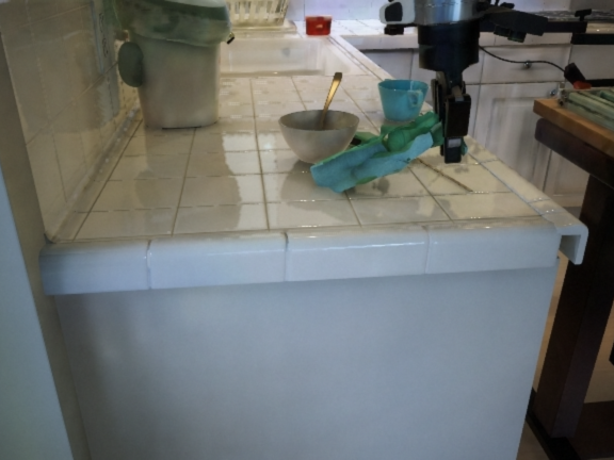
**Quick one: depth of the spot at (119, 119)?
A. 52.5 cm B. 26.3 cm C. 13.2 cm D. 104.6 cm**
D

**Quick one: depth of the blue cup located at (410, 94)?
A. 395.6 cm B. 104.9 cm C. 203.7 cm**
B

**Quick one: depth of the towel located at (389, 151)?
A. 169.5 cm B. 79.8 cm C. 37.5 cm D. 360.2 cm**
B

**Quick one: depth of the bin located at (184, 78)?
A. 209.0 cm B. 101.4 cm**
B

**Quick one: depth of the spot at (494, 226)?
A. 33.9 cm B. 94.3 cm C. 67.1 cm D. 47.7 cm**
C

